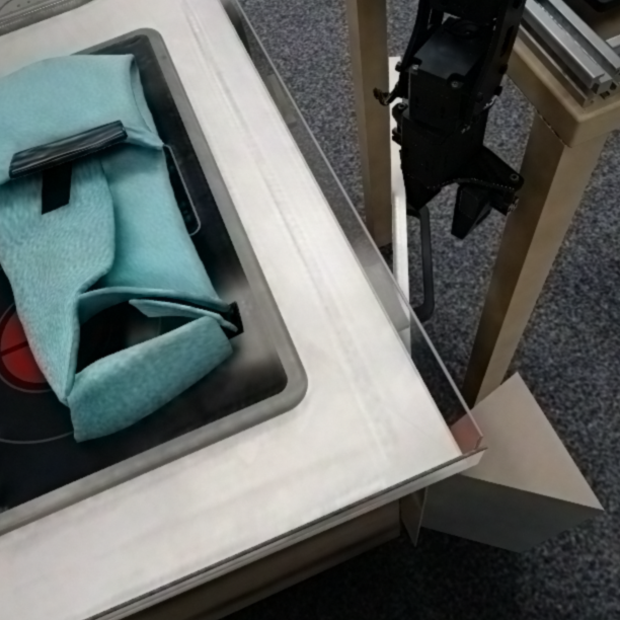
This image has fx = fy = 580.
So how much further back is the spot at (313, 74) than the teal cloth at (97, 218), then (millimeters)? Tell me briefly.
Answer: The gap is 821 millimetres.
Which is closer to where the photo was taken from, the spot at (487, 311) or the spot at (330, 230)? Tell me briefly.
Answer: The spot at (330, 230), it seems.
So how far is the spot at (585, 209) from the spot at (613, 213) (millimeters)? Tell me briefly.
Answer: That's roughly 41 millimetres.
The spot at (585, 209) — depth (millimeters)? Tell me briefly.
Answer: The depth is 892 millimetres.
I want to know how far the spot at (613, 213) is from the camera. Measure in millimeters. Tell me briefly.
Answer: Close to 881 millimetres.
